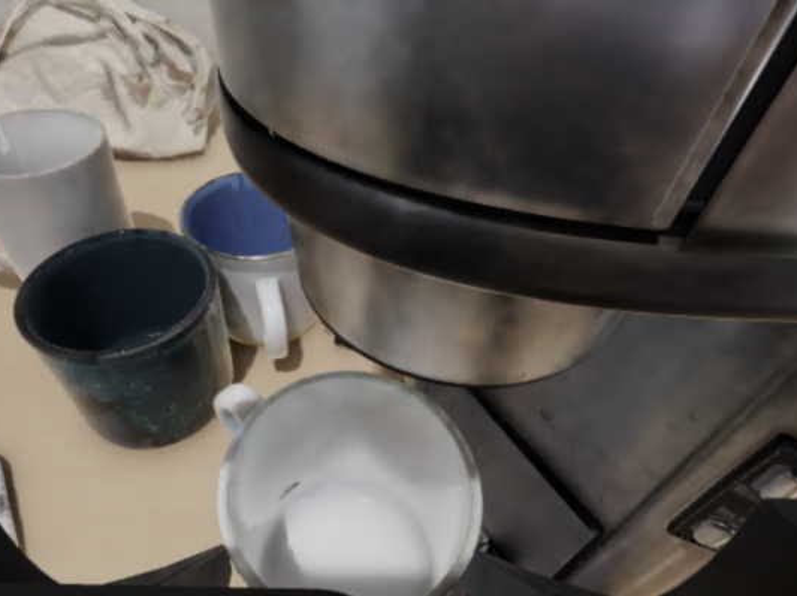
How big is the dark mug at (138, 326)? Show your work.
Real size ≈ 13.3 cm
Opposite edges: (76, 242), (209, 424)
Size in pixels = √((209 − 76)² + (424 − 242)²) = 225 px
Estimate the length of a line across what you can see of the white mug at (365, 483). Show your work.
Real size ≈ 7.6 cm
Opposite edges: (218, 483), (481, 483)
Size in pixels = 481 − 218 = 263 px
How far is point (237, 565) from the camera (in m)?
0.13
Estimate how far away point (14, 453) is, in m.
0.30
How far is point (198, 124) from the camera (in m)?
0.55
